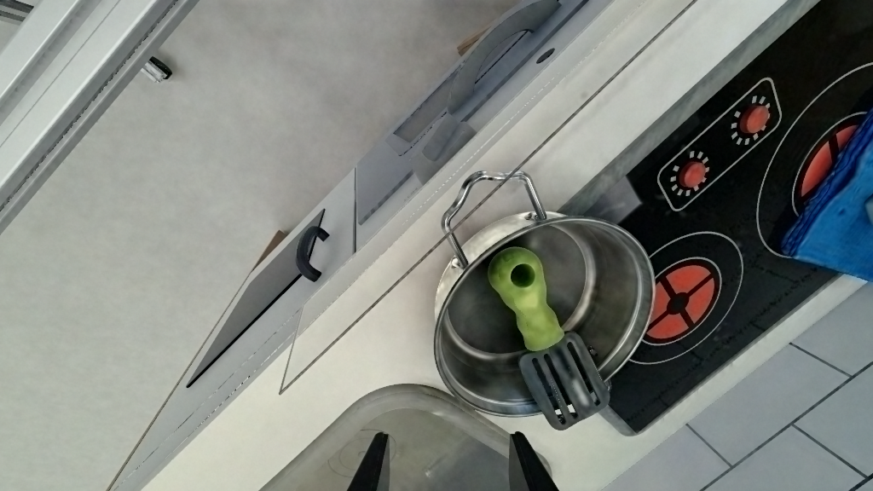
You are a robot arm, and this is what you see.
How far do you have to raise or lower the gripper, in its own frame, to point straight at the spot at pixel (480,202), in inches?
2 in up.

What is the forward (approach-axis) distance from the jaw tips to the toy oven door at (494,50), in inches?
Around 12 in.

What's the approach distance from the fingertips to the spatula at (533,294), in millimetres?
Around 63 mm.

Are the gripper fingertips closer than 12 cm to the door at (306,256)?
No.

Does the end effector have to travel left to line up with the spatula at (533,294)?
No.

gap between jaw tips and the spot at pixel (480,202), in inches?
Around 3 in.

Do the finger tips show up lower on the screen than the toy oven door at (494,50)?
Yes.

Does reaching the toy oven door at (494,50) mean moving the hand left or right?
Right.

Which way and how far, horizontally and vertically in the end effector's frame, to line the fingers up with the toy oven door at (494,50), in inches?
2 in right and 9 in up.

